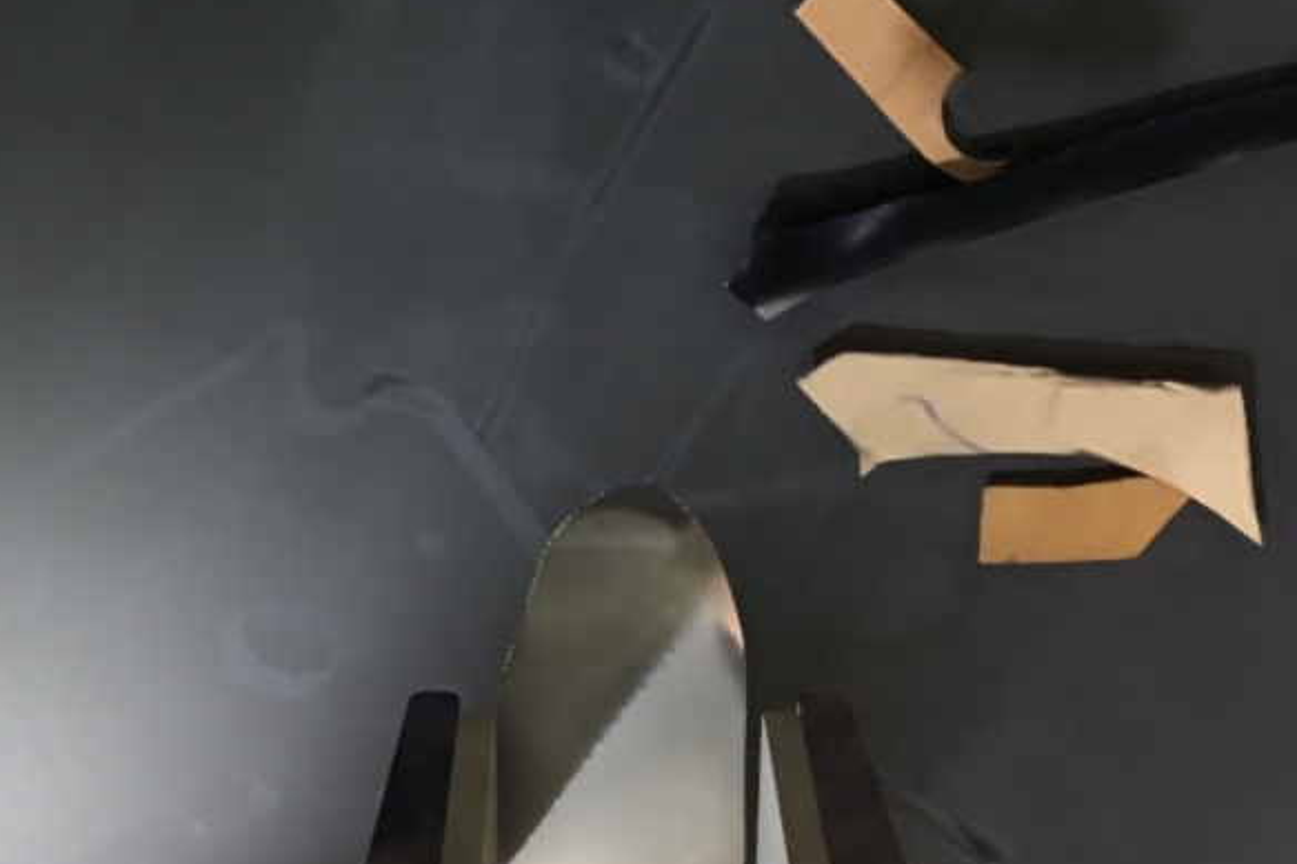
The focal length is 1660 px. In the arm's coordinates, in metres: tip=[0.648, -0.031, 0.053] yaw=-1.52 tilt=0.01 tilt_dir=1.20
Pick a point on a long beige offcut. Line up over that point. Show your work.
Long beige offcut: pixel (1211, 429)
Where the gripper would land: (615, 386)
Error right in the image ≈ 0.080 m
Error up in the image ≈ -0.004 m
Image right, in the arm's axes = (cos(yaw), sin(yaw)) = (cos(-1.52), sin(-1.52)) = (0.051, -0.999)
Image up, in the arm's axes = (-sin(yaw), cos(yaw)) = (0.999, 0.051)
Move = error right × image right + error up × image up = 0.080 × (0.051, -0.999) + (-0.004) × (0.999, 0.051) = (0.000, -0.080) m
Target = tip + move = (0.648, -0.031) + (0.000, -0.080) = (0.648, -0.111) m
Distance to move = √(0.000² + (-0.080)²) = 0.080 m
Lined up before the move (within 0.02 m)? 0.080 ≥ 0.02, so no
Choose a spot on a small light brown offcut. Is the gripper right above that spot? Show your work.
Small light brown offcut: pixel (1031, 523)
Where the gripper would land: (615, 386)
Error right in the image ≈ 0.057 m
Error up in the image ≈ -0.019 m
Image right, in the arm's axes = (cos(yaw), sin(yaw)) = (cos(-1.52), sin(-1.52)) = (0.051, -0.999)
Image up, in the arm's axes = (-sin(yaw), cos(yaw)) = (0.999, 0.051)
Move = error right × image right + error up × image up = 0.057 × (0.051, -0.999) + (-0.019) × (0.999, 0.051) = (-0.016, -0.058) m
Target = tip + move = (0.648, -0.031) + (-0.016, -0.058) = (0.632, -0.089) m
Distance to move = √((-0.016)² + (-0.058)²) = 0.060 m
Lined up (within 0.02 m)? 0.060 ≥ 0.02, so no
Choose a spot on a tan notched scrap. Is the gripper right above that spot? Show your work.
Tan notched scrap: pixel (916, 61)
Where the gripper would land: (615, 386)
Error right in the image ≈ 0.037 m
Error up in the image ≈ 0.046 m
Image right, in the arm's axes = (cos(yaw), sin(yaw)) = (cos(-1.52), sin(-1.52)) = (0.051, -0.999)
Image up, in the arm's axes = (-sin(yaw), cos(yaw)) = (0.999, 0.051)
Move = error right × image right + error up × image up = 0.037 × (0.051, -0.999) + 0.046 × (0.999, 0.051) = (0.048, -0.035) m
Target = tip + move = (0.648, -0.031) + (0.048, -0.035) = (0.696, -0.066) m
Distance to move = √(0.048² + (-0.035)²) = 0.059 m
Lined up (within 0.02 m)? 0.059 ≥ 0.02, so no
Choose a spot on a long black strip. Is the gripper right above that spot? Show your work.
Long black strip: pixel (1053, 183)
Where the gripper would land: (615, 386)
Error right in the image ≈ 0.056 m
Error up in the image ≈ 0.030 m
Image right, in the arm's axes = (cos(yaw), sin(yaw)) = (cos(-1.52), sin(-1.52)) = (0.051, -0.999)
Image up, in the arm's axes = (-sin(yaw), cos(yaw)) = (0.999, 0.051)
Move = error right × image right + error up × image up = 0.056 × (0.051, -0.999) + 0.030 × (0.999, 0.051) = (0.033, -0.054) m
Target = tip + move = (0.648, -0.031) + (0.033, -0.054) = (0.681, -0.085) m
Distance to move = √(0.033² + (-0.054)²) = 0.063 m
Lined up (within 0.02 m)? 0.063 ≥ 0.02, so no
